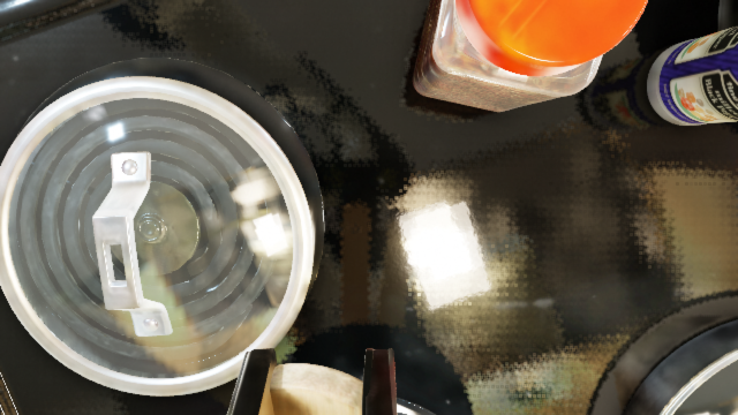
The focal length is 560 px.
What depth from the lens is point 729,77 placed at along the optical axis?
0.24 meters

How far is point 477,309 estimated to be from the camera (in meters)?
0.32

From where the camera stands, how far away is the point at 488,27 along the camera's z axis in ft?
0.54

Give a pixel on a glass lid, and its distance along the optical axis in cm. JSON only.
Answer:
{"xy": [195, 232], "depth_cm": 29.1}

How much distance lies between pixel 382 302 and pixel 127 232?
14.3 centimetres

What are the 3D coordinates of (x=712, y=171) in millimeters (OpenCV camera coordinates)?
(194, -21, 314)

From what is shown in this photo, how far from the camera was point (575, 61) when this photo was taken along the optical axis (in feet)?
0.54

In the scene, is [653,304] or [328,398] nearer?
[328,398]

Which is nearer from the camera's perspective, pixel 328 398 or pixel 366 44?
pixel 328 398

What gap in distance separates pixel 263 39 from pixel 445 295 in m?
0.18

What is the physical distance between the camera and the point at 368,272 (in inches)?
12.68

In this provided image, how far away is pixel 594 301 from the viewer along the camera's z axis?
0.32m

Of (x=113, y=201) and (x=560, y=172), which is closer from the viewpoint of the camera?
(x=113, y=201)

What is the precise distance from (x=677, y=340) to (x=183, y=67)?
0.32 m

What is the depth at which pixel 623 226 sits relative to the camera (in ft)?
1.04

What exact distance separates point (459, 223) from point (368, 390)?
0.20 meters

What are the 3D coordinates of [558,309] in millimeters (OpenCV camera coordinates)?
(110, 59, 324)

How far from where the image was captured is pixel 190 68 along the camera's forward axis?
0.31 metres
